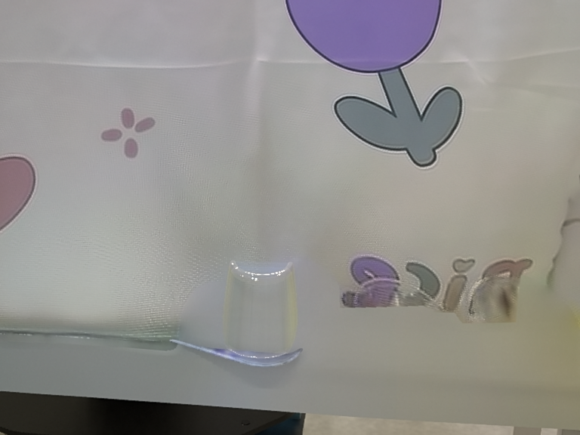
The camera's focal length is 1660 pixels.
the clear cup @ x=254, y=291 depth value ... 1.61 meters
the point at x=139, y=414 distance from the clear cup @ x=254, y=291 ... 0.80 meters
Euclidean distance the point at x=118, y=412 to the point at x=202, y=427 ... 0.13 meters
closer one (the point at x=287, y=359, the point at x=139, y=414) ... the point at x=287, y=359
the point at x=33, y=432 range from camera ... 2.32 meters
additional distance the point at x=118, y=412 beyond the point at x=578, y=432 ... 0.69 meters
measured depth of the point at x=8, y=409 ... 2.36 meters
